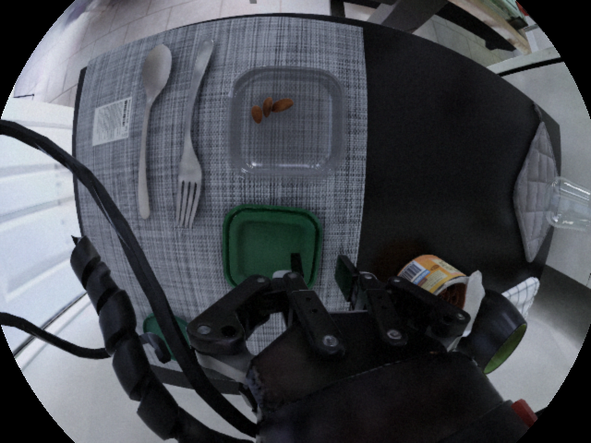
Which of these is closer to the viewer: the grey pot holder located at column 527, row 181 or the silver spoon located at column 157, row 67? The silver spoon
What's the depth to the spot at pixel column 179, row 134? I need it in millimeters. Roughly 166 mm
Camera distance of the fork located at column 188, row 157? I need it in millimeters. Roughly 166 mm
Check: the small clear lunchbox located at column 315, row 152 nearer than 120 mm to camera? No
